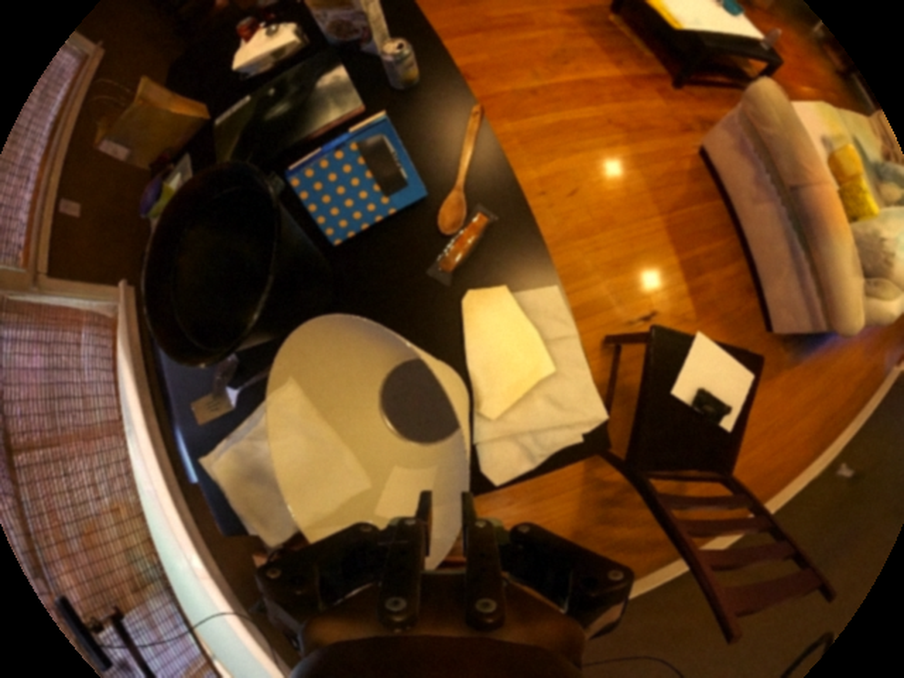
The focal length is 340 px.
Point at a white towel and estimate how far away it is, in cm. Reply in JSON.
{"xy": [550, 400], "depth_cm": 54.6}
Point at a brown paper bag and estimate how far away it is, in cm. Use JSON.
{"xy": [150, 130], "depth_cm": 50.2}
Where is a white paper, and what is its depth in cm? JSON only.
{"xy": [698, 373], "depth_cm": 80.6}
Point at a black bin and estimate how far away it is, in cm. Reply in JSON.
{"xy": [225, 287], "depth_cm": 51.1}
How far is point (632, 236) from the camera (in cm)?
127.4
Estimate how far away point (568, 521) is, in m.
1.286
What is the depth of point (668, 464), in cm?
81.2
